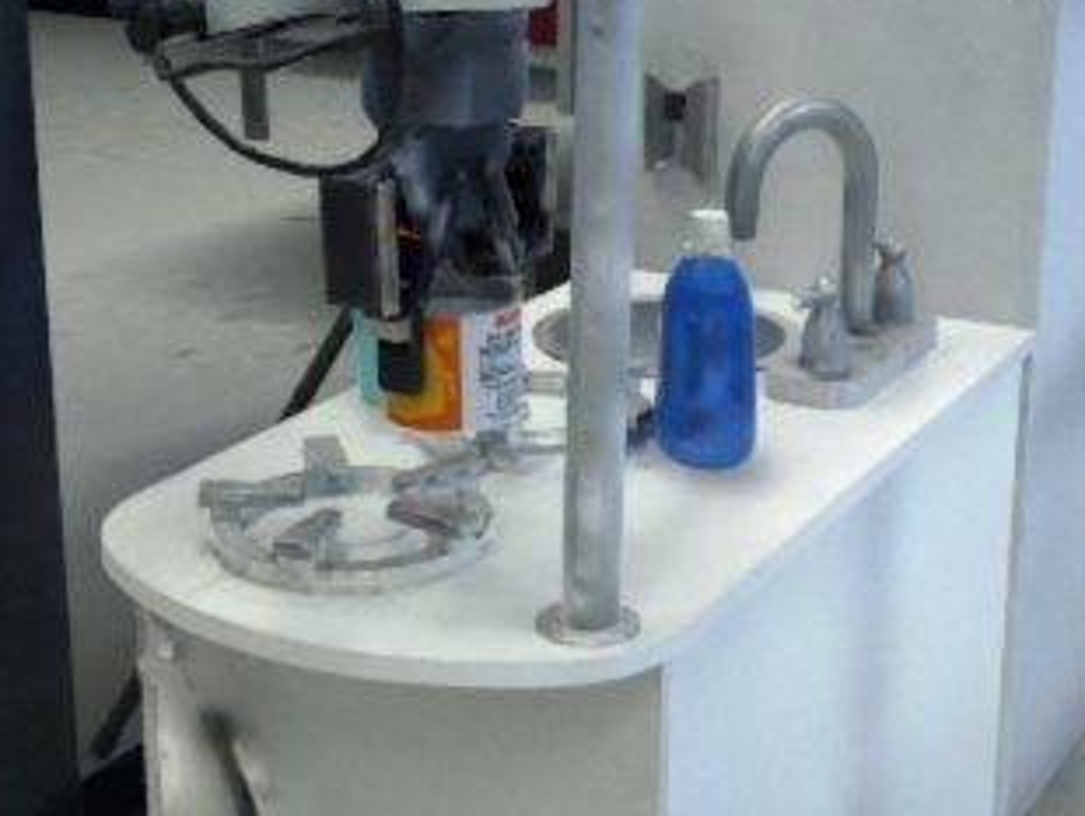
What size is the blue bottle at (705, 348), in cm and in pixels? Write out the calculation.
Physical size ≈ 10.9 cm
Endpoints: (705, 255), (705, 471)
Size in the image = 471 − 255 = 216 px
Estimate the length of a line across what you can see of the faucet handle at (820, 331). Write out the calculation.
Physical size ≈ 5.1 cm
Endpoints: (815, 284), (826, 374)
Size in the image = √((826 − 815)² + (374 − 284)²) = 91 px
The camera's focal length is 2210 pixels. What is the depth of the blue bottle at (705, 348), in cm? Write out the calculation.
Depth = focal length × physical size ÷ size in the image = 2210 × 10.9 ÷ 216 = 111.5 cm
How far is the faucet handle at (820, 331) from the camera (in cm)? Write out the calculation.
Depth = focal length × physical size ÷ size in the image = 2210 × 5.1 ÷ 91 = 123.9 cm
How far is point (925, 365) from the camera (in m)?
1.293
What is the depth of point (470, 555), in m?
1.002
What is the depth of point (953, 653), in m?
1.326
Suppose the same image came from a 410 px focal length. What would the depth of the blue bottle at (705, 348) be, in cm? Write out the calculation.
Depth = focal length × physical size ÷ size in the image = 410 × 10.9 ÷ 216 = 20.7 cm
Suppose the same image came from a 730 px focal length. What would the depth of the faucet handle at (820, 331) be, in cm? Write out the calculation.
Depth = focal length × physical size ÷ size in the image = 730 × 5.1 ÷ 91 = 40.9 cm
